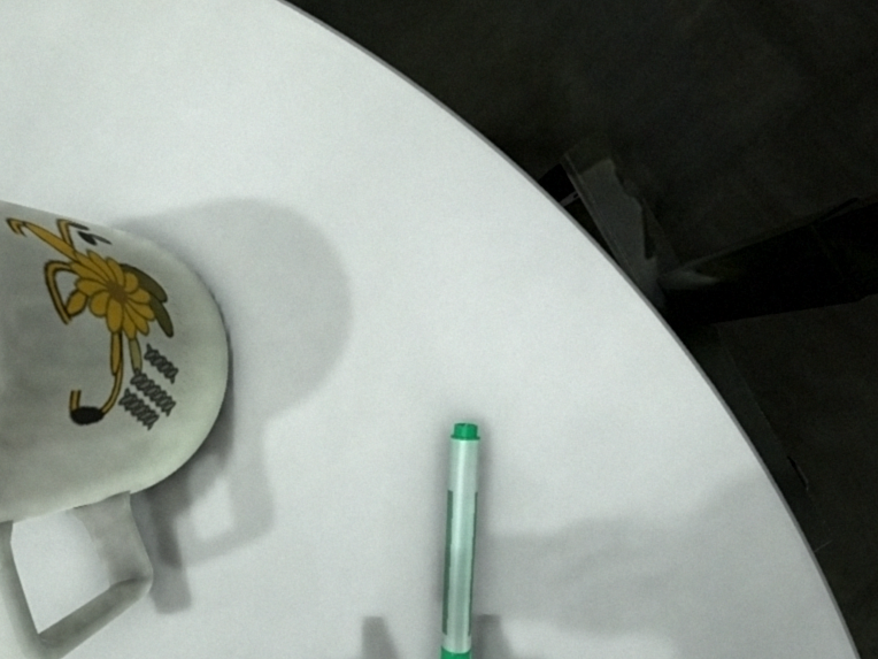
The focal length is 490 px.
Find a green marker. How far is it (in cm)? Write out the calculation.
Pixel: (454, 553)
Endpoints: (454, 652), (465, 423)
Apparent span = √((465 - 454)² + (652 - 423)²) = 229 px
Real span ≈ 7.6 cm
Distance = focal length × real span / apparent span = 490 × 7.6 / 229 = 16.3 cm
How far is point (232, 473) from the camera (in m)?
0.17
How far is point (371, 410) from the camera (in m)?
0.17
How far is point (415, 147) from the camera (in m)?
0.17
